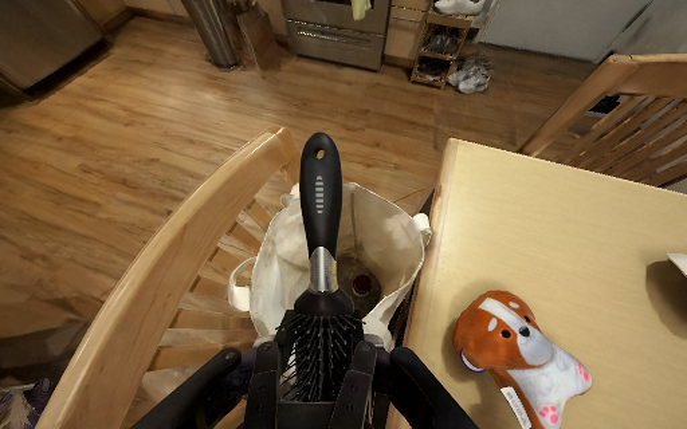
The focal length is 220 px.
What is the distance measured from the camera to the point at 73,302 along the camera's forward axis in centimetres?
104.3

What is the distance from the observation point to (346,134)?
1495 millimetres

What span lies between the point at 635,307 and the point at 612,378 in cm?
11.2

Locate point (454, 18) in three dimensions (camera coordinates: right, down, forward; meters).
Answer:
(0.664, -1.179, 1.316)

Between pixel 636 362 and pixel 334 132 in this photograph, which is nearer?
pixel 636 362

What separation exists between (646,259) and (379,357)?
0.499m

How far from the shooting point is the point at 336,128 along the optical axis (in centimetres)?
152.3

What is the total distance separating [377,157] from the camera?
1.406 m

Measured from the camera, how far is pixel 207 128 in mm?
1536

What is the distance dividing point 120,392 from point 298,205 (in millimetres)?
288

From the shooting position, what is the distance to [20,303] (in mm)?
1043

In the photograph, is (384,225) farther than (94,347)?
Yes

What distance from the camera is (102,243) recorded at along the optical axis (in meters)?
1.171

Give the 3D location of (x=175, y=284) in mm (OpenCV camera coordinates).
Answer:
(-204, 85, 266)

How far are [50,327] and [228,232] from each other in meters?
1.417

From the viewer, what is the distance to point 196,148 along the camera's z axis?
1456mm

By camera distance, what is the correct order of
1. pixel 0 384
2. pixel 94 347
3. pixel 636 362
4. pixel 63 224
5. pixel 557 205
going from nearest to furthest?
pixel 94 347, pixel 636 362, pixel 557 205, pixel 0 384, pixel 63 224
